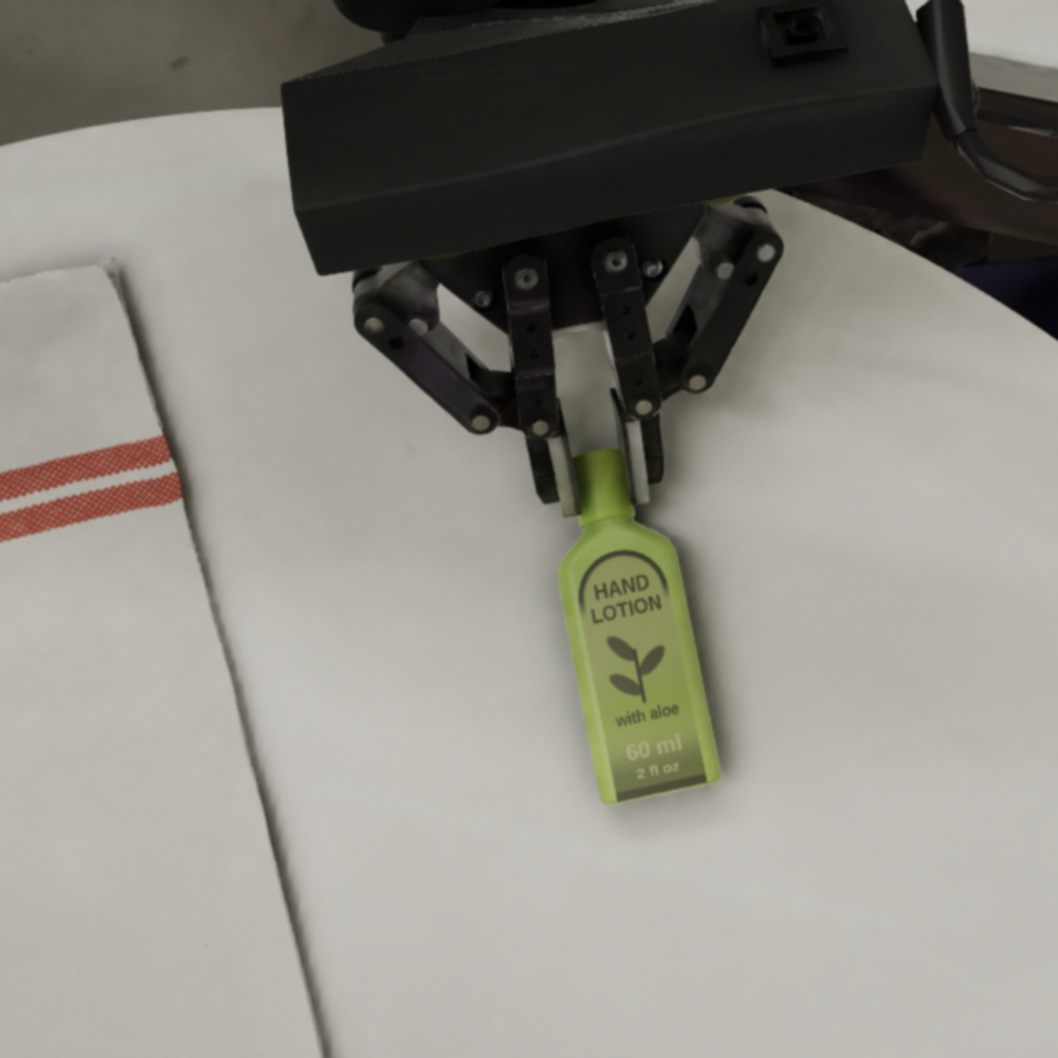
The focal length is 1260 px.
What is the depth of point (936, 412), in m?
0.462
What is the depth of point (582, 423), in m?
0.459
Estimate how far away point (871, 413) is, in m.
0.461
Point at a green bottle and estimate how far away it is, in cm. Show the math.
Position in the image: (652, 627)
Edges: (607, 519), (662, 794)
Size in the image = sqrt((662 - 607)^2 + (794 - 519)^2) = 280 px
Physical size ≈ 9.4 cm
Distance = focal length * physical size / size in the image = 1260 * 9.4 / 280 = 42.3 cm
